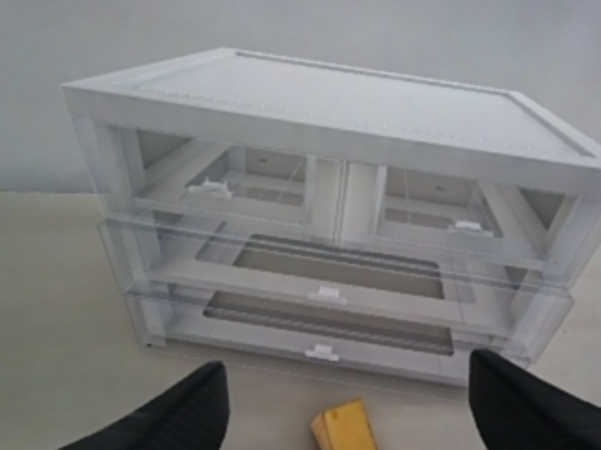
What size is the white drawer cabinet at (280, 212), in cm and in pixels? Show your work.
True size ≈ 35.5 cm
Edge pixels: (91, 181), (587, 263)
Size in the image = √((587 − 91)² + (263 − 181)²) = 503 px
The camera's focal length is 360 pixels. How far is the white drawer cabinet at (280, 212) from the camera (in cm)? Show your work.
Depth = focal length × true size / size in the image = 360 × 35.5 / 503 = 25.4 cm
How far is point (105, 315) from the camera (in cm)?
36.8
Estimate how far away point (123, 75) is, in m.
0.249
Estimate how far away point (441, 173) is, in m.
0.218
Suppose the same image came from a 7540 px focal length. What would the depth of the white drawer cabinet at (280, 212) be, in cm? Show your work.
Depth = focal length × true size / size in the image = 7540 × 35.5 / 503 = 532.1 cm
